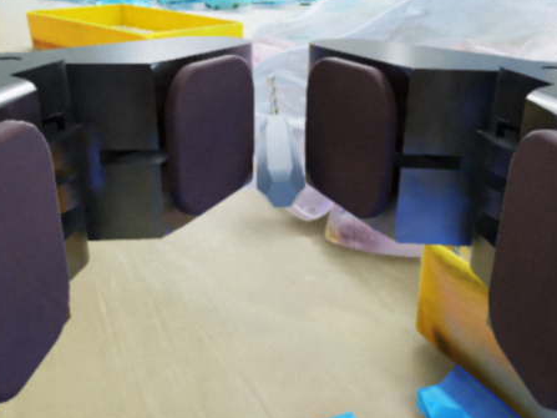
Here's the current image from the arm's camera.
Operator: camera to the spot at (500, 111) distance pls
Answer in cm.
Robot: 9.0 cm
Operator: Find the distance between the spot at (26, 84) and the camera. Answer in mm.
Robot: 72 mm
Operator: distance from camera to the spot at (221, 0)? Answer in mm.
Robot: 1088 mm
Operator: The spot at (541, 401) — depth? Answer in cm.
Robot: 6.5 cm
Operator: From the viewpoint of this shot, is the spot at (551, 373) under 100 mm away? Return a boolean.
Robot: true
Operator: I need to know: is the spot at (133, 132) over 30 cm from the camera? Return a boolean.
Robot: false
